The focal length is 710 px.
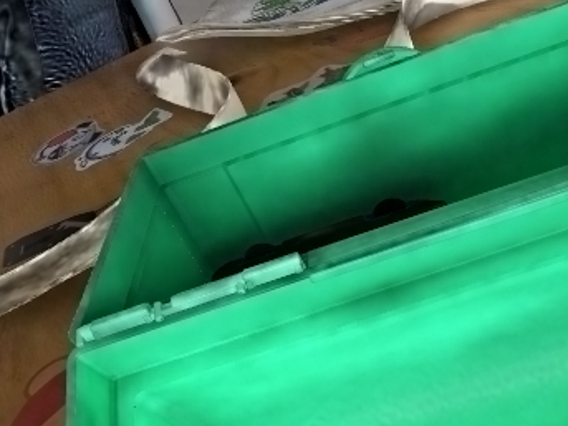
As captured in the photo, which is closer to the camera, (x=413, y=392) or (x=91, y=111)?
(x=413, y=392)

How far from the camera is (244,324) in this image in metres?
0.123

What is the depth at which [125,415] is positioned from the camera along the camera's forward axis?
126mm

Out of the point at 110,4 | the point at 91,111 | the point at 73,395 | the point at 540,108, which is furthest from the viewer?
the point at 110,4

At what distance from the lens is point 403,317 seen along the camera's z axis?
12.2cm

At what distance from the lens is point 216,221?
199mm

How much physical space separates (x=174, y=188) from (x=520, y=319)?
10.3cm

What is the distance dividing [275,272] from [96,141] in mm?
332

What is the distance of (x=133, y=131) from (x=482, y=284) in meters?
0.326

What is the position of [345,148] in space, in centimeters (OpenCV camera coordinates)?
(1.6, -1.7, 18.8)

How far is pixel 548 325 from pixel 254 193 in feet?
0.300

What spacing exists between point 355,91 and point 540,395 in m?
0.089

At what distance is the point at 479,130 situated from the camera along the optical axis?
186 millimetres

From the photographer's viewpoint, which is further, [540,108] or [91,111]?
[91,111]

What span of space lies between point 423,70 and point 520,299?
0.077m

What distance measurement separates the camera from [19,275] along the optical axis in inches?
9.70

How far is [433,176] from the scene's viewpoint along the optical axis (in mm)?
192

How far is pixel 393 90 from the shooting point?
0.597 ft

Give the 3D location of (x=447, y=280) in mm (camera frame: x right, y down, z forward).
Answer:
(28, 11, 119)

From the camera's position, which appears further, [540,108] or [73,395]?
[540,108]

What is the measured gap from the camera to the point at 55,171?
1.333ft

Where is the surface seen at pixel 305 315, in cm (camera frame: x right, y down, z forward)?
(0.4, 1.8, 12.4)

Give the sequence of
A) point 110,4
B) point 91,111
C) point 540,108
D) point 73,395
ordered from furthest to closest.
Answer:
point 110,4 → point 91,111 → point 540,108 → point 73,395
